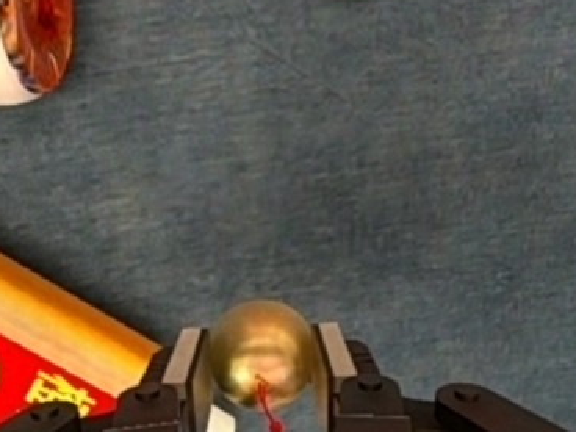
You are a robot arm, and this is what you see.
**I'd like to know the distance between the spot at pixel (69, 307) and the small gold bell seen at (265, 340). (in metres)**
Approximately 0.101 m

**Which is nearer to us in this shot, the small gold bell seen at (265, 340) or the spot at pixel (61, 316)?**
The small gold bell seen at (265, 340)

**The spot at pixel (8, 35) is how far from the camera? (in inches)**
Approximately 6.4 in

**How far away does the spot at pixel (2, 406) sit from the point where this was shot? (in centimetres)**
Approximately 18.2 cm

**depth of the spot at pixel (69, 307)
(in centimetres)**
Approximately 21.0 cm

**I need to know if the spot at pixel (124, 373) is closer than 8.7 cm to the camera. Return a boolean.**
False

